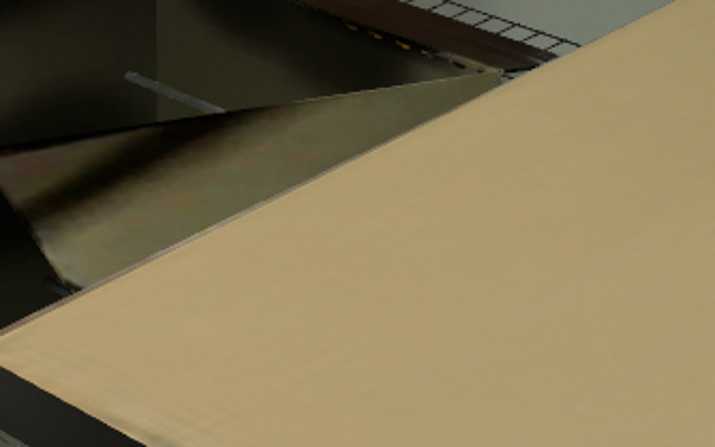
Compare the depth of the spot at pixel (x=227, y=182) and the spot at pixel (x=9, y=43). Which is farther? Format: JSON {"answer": "spot at pixel (x=9, y=43)"}
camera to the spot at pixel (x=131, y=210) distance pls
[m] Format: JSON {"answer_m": 1.78}
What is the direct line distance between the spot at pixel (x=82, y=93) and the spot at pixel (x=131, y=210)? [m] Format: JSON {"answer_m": 0.51}
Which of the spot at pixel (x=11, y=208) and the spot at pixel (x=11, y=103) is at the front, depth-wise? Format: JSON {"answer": "spot at pixel (x=11, y=208)"}
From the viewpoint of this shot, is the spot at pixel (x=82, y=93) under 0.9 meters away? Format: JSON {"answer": false}
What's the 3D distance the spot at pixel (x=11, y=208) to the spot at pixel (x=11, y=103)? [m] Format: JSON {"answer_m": 0.43}
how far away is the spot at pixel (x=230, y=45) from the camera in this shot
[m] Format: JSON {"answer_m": 2.20}
